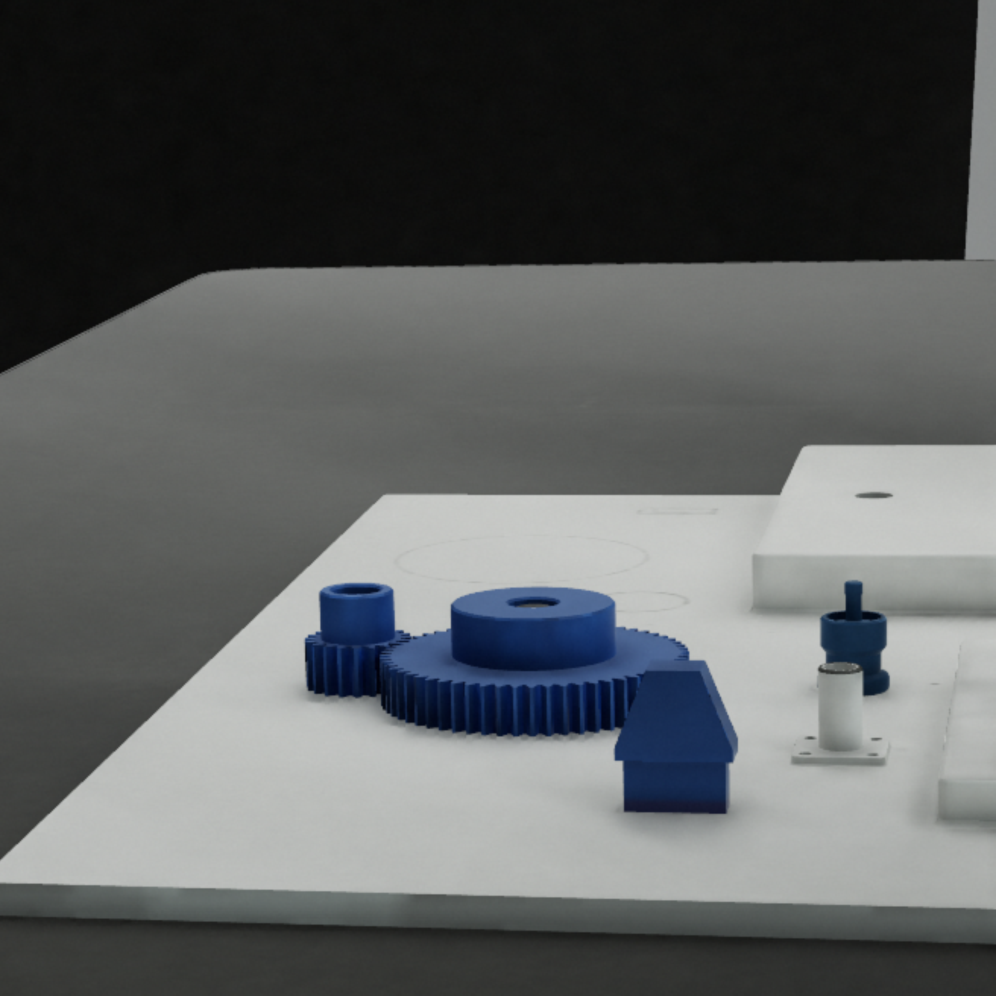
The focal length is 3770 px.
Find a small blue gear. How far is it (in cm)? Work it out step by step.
Location: (343, 670)
Opposite edges: (305, 640), (409, 640)
Apparent size = 409 − 305 = 104 px
Actual size ≈ 2.2 cm
Depth = focal length × actual size ÷ apparent size = 3770 × 2.2 ÷ 104 = 79.8 cm
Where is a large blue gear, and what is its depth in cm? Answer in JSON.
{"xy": [554, 665], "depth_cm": 74.9}
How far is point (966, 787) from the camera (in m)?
0.657
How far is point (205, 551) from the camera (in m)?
0.976
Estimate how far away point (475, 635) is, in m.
0.753
